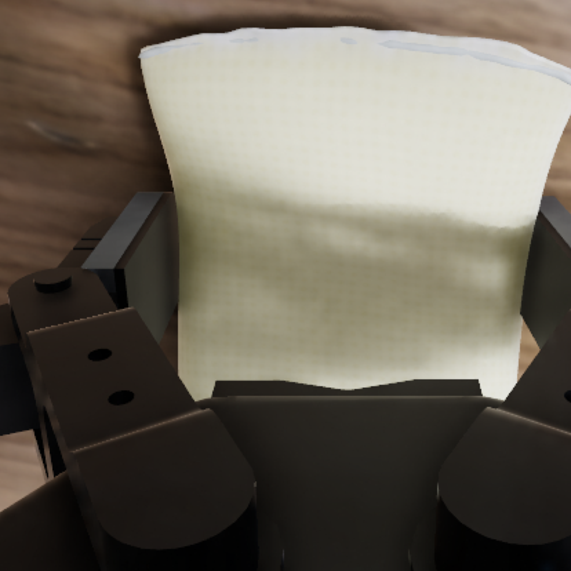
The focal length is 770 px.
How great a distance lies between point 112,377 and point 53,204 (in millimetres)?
93

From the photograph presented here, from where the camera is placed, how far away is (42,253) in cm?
17.2

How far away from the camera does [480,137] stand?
11.9cm

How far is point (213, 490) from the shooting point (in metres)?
0.063

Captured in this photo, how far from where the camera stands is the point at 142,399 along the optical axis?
7.9cm

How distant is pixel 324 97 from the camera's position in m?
0.124

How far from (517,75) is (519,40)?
0.116 feet

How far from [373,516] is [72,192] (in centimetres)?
11.4

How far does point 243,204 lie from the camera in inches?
5.49

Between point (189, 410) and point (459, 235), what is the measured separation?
0.072 metres

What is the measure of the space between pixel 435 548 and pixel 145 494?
0.024m

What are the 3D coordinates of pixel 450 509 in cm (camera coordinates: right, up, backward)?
(1.3, -1.7, -6.0)

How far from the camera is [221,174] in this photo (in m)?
0.137

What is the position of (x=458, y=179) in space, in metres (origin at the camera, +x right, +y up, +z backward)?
(0.029, 0.018, -0.125)

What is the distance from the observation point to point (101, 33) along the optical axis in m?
0.149

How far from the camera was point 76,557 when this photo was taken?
0.070 m

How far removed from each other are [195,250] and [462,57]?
6.2 centimetres

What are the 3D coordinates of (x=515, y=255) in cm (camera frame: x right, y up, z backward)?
(4.2, 0.5, -13.7)
